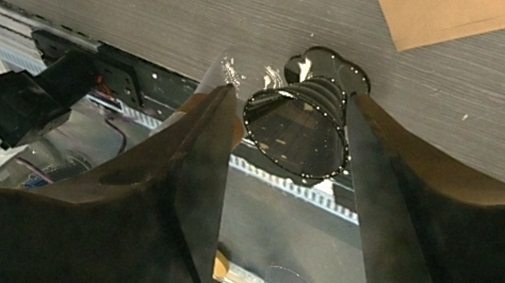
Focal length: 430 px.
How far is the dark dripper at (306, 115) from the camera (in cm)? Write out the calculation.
Actual span ≈ 12.2 cm
Edges: (276, 164), (343, 58)
Apparent span = √((343 − 276)² + (164 − 58)²) = 125 px
Depth = focal length × actual span / apparent span = 430 × 12.2 / 125 = 42.0 cm
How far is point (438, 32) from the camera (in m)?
0.345
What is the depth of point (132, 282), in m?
0.066
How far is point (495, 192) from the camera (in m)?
0.070
